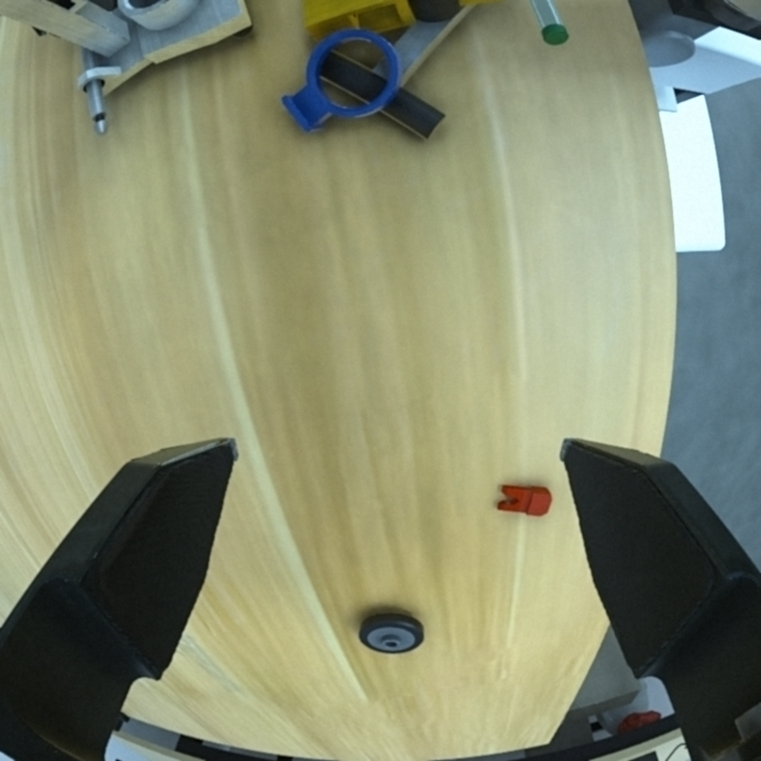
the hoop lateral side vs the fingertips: Left
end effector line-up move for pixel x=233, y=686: 174 millimeters to the left, then 405 millimeters down
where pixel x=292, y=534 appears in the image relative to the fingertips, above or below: Below
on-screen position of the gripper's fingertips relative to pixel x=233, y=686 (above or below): Above
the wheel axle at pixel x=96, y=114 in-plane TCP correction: 138 millimeters to the left, then 112 millimeters up
